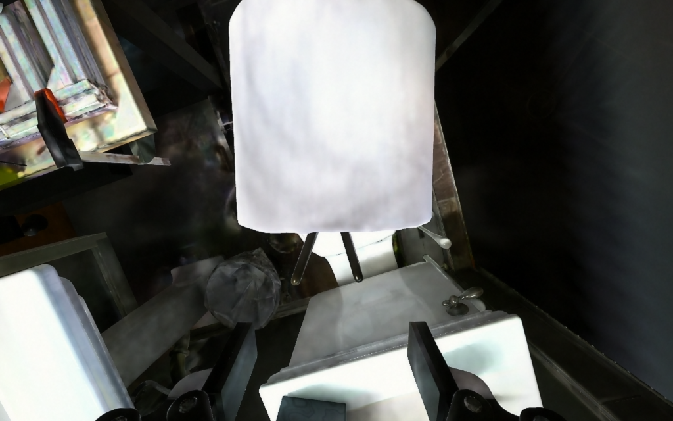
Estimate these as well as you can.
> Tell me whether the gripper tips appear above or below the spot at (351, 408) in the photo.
Above.
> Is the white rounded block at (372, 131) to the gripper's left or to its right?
Right.
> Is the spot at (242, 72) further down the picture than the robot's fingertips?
No.
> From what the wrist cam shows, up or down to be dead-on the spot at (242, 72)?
Up.
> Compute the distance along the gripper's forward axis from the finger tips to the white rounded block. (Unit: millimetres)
9mm.
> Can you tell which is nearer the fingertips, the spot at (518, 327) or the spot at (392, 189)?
The spot at (392, 189).
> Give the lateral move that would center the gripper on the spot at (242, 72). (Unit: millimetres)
Left: 44mm.
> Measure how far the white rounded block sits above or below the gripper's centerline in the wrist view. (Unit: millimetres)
Up: 97mm.
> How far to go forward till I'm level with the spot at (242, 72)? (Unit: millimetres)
26mm.
